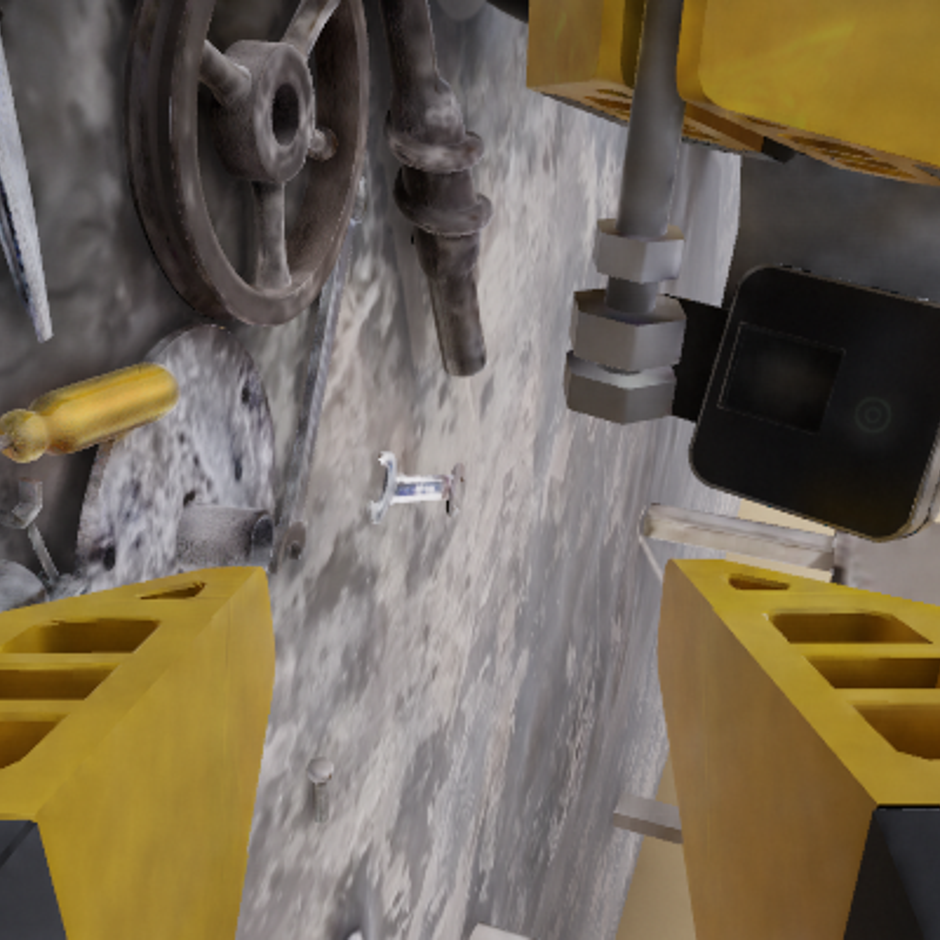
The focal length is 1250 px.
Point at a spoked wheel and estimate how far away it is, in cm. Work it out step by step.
Pixel: (257, 135)
Endpoints: (245, 40), (245, 321)
Apparent size = 321 - 40 = 281 px
Real size ≈ 9.5 cm
Distance from the camera = focal length × real size / apparent size = 1250 × 9.5 / 281 = 42.3 cm
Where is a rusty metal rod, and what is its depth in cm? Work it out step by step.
Pixel: (447, 198)
Endpoints: (392, 194), (472, 181)
Apparent size = √((472 - 392)² + (194 - 181)²) = 81 px
Real size ≈ 3.8 cm
Distance from the camera = focal length × real size / apparent size = 1250 × 3.8 / 81 = 58.6 cm
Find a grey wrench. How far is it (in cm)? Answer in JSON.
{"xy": [330, 309], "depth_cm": 53.4}
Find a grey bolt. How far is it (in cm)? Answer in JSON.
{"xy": [607, 365], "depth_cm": 15.1}
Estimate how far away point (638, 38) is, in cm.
14.2
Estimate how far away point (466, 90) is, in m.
0.68
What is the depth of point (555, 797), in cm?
138.6
